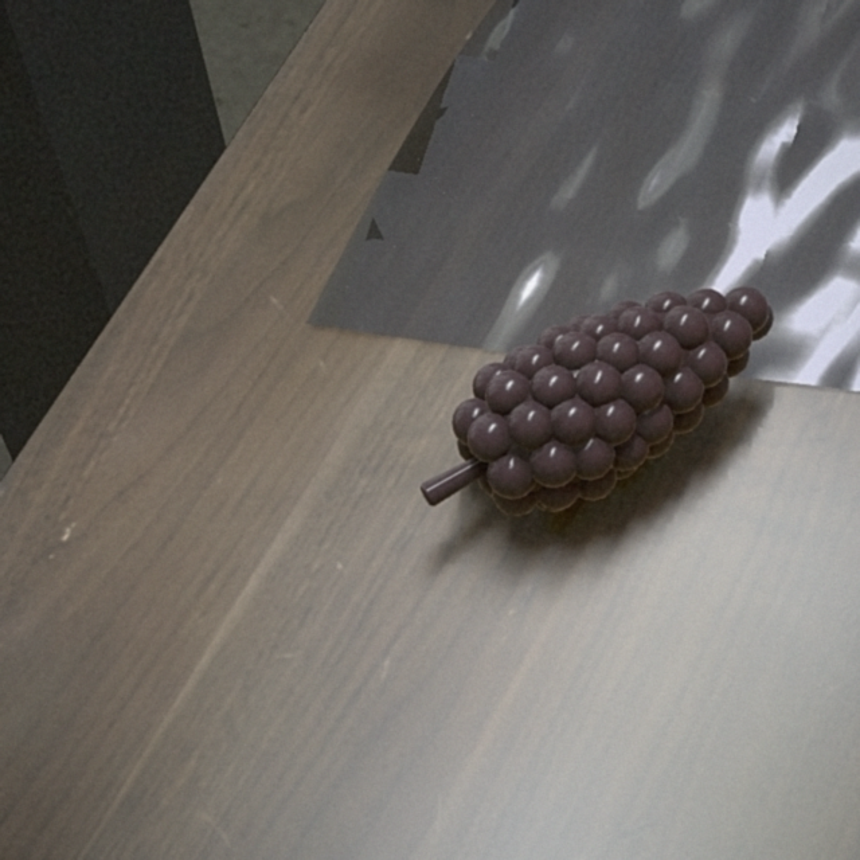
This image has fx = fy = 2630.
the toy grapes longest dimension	14.4 cm
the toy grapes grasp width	6.0 cm
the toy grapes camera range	93.5 cm
